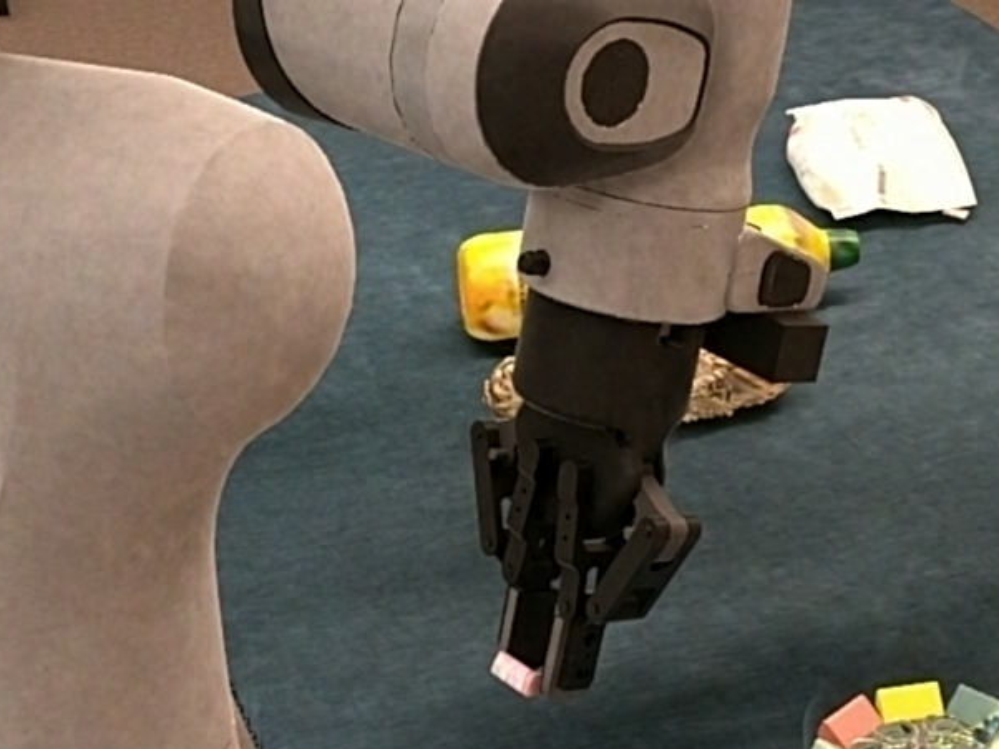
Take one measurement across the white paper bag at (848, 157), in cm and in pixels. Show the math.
Real size: about 11.0 cm
Endpoints: (788, 157), (960, 157)
Size in pixels = 960 - 788 = 172 px
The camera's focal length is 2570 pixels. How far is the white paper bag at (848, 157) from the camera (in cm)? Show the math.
Distance from the camera = focal length * real size / size in pixels = 2570 * 11.0 / 172 = 164.4 cm
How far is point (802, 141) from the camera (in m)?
1.643
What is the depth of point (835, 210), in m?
1.576
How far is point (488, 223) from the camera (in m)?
1.645
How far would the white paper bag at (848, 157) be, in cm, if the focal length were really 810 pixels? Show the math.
Distance from the camera = focal length * real size / size in pixels = 810 * 11.0 / 172 = 51.8 cm
